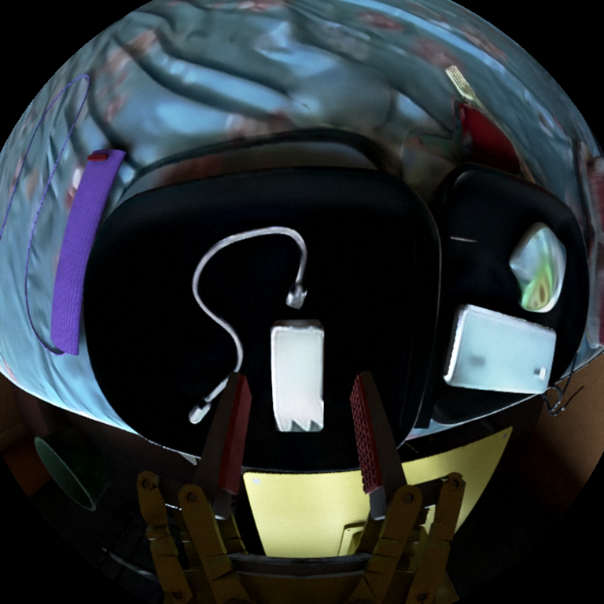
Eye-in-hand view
A straight line from the small translucent packet at (545, 250) to the green tub at (98, 463) would be 1344 mm long.
Measured from the camera, the dark cable at (550, 384) is 126 mm away.
Of the green tub at (98, 463) and the white power bank at (520, 351), the one in front from the camera's view is the white power bank.
Between point (163, 310) and the white adapter at (301, 403), the one that comes first in depth is the white adapter at (301, 403).
The picture puts the small translucent packet at (545, 250) at a depth of 115 mm.
In terms of distance to the camera, between point (376, 472) and point (387, 200) the larger belongs to point (387, 200).
The camera is separated from point (500, 266) by 143 mm.
